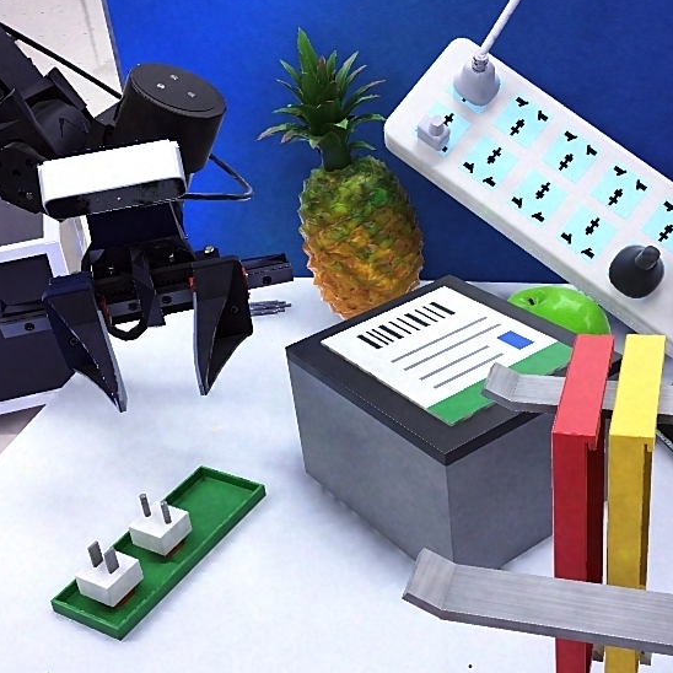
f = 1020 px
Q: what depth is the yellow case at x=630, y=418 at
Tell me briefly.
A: Approximately 32.6 centimeters.
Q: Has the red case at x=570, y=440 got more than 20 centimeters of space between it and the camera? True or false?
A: True.
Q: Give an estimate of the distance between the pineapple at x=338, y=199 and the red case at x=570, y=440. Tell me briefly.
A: 46.2 centimeters or so.
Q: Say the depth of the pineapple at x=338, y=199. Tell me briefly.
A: Approximately 76.0 centimeters.
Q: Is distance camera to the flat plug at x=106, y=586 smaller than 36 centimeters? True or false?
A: False.
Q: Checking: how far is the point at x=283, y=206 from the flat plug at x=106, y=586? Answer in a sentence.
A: The distance is about 42.0 centimeters.
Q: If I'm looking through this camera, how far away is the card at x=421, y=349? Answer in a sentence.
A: I'd say 58.5 centimeters.
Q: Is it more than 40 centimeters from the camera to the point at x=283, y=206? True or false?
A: True.
